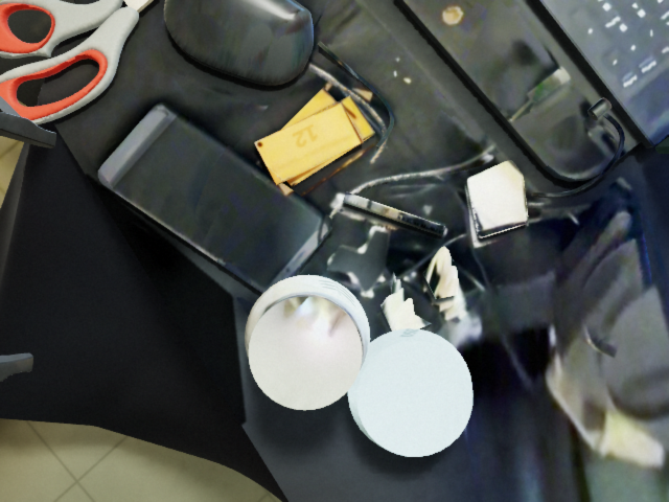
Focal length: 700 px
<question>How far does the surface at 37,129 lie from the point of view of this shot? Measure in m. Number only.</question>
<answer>0.257</answer>
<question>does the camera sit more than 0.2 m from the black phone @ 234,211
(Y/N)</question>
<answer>Y</answer>
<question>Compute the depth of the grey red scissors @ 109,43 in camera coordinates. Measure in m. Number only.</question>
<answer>0.500</answer>
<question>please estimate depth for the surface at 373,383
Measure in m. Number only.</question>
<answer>0.458</answer>
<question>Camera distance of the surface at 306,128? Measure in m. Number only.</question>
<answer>0.505</answer>
